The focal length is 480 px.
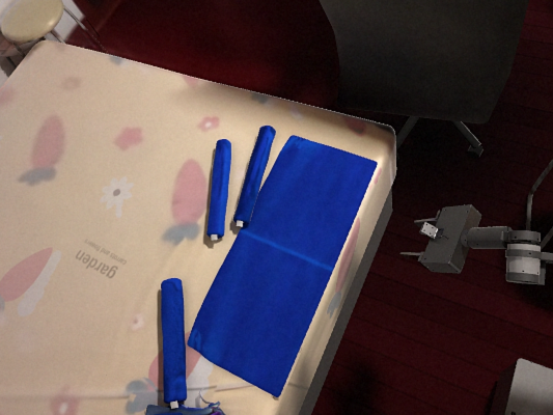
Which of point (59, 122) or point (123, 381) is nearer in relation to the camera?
point (123, 381)

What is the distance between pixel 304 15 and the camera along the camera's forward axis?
97.41 inches

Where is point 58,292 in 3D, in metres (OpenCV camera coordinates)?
(-0.640, 0.249, 1.440)

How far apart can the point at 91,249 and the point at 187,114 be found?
53.0 centimetres

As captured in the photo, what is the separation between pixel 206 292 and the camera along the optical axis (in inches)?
52.28

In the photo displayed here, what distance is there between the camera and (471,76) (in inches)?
49.52

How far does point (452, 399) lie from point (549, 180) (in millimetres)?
900

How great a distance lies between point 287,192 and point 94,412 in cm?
77.6

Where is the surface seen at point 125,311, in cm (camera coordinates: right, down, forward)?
(-42.0, 29.0, 135.4)

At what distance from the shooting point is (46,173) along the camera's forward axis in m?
1.670

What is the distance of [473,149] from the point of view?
73.76 inches

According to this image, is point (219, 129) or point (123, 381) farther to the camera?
point (219, 129)

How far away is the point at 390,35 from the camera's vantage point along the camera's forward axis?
125.5 centimetres

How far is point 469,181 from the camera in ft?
6.147

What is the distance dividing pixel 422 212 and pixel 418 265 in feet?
0.715

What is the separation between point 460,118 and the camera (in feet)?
4.879
